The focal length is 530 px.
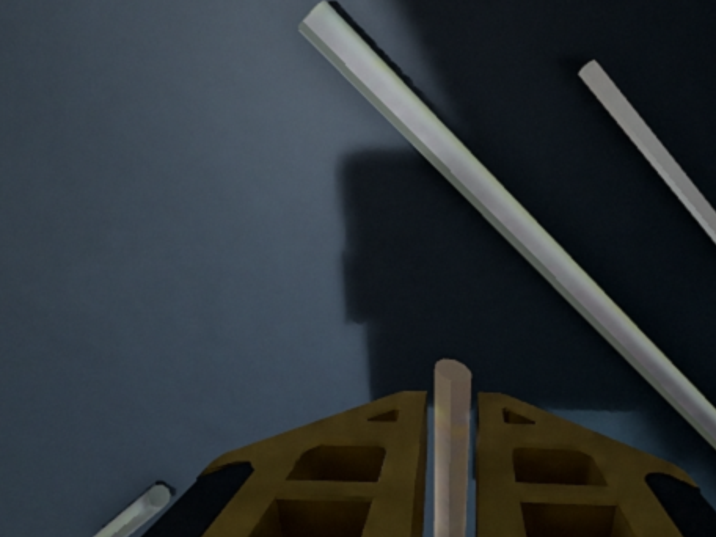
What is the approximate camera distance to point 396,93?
9.7cm

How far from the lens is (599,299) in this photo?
0.364ft

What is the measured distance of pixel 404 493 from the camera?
0.199ft

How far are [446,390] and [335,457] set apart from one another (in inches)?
0.82

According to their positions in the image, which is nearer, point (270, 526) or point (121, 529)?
point (270, 526)

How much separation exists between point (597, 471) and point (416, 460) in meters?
0.02

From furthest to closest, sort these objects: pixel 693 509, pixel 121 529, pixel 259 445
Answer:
pixel 121 529 → pixel 259 445 → pixel 693 509

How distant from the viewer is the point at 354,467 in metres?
0.08

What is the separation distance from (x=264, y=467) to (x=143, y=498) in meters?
0.12

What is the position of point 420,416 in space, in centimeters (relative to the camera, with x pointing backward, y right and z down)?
(-8.0, 1.0, 2.2)

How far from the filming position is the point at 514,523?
5.4 cm

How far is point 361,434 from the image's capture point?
0.249 ft

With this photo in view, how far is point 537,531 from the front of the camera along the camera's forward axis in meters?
0.06

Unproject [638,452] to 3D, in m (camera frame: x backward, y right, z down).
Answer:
(-0.065, 0.037, 0.024)

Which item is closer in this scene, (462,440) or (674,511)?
(674,511)

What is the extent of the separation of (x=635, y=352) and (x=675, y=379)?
0.046 feet

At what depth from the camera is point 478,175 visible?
0.10 meters
